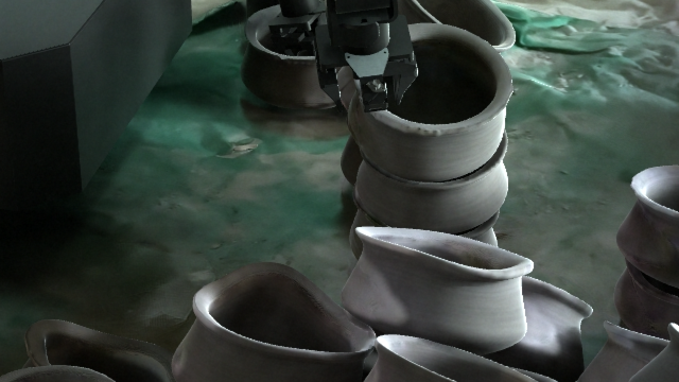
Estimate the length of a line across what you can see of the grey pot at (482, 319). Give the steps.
True size ≈ 17.1 cm
Edges: (351, 273), (523, 306)
Size in pixels = √((523 - 351)² + (306 - 273)²) = 175 px
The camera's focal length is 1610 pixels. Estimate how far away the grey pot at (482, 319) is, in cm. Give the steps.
Distance = focal length · true size / size in pixels = 1610 · 17.1 / 175 = 157.3 cm
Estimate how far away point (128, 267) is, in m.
1.980
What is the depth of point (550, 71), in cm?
245.6
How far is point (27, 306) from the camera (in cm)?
190.2
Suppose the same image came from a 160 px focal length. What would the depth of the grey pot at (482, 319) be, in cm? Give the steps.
Distance = focal length · true size / size in pixels = 160 · 17.1 / 175 = 15.6 cm
